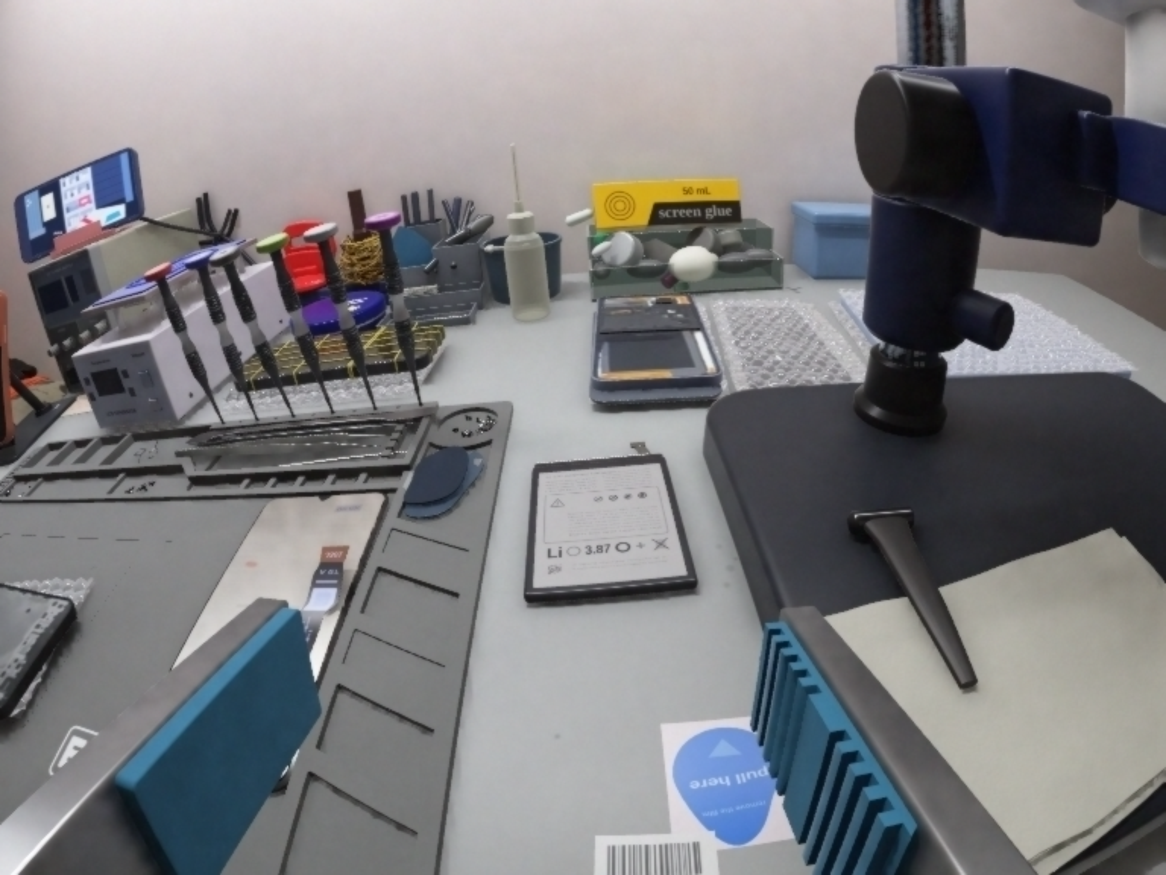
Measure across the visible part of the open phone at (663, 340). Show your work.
True size ≈ 7.8 cm
Edge pixels: (593, 344), (710, 339)
Apparent size = sqrt((710 - 593)^2 + (344 - 339)^2) = 117 px
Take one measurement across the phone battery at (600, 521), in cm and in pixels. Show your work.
True size ≈ 6.4 cm
Edge pixels: (528, 529), (680, 514)
Apparent size = sqrt((680 - 528)^2 + (529 - 514)^2) = 153 px
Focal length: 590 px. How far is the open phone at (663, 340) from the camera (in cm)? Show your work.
Depth = focal length * true size / apparent size = 590 * 7.8 / 117 = 39.3 cm
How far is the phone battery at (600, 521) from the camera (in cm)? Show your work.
Depth = focal length * true size / apparent size = 590 * 6.4 / 153 = 24.7 cm
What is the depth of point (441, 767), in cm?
14.9
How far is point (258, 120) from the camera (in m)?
0.51
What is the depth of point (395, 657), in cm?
18.8
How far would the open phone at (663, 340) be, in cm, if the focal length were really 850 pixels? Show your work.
Depth = focal length * true size / apparent size = 850 * 7.8 / 117 = 56.7 cm
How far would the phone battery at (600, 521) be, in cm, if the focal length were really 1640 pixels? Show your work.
Depth = focal length * true size / apparent size = 1640 * 6.4 / 153 = 68.6 cm
